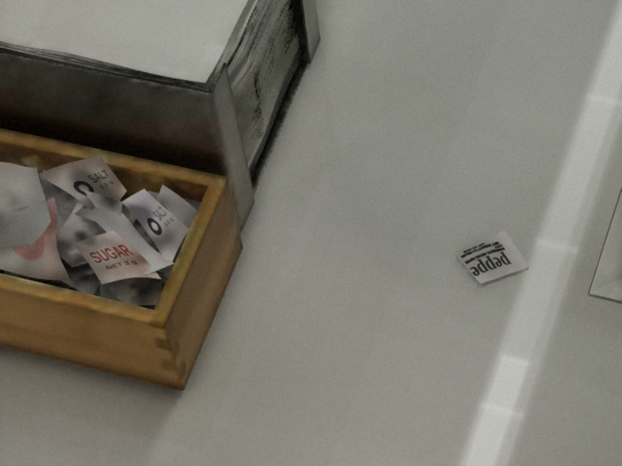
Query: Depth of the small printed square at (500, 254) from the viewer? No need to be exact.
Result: Approximately 0.87 meters.
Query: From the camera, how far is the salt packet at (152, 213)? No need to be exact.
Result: Approximately 0.83 meters.
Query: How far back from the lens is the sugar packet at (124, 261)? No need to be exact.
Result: Approximately 0.82 meters.
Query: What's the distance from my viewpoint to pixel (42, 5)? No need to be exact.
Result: Approximately 0.86 meters.
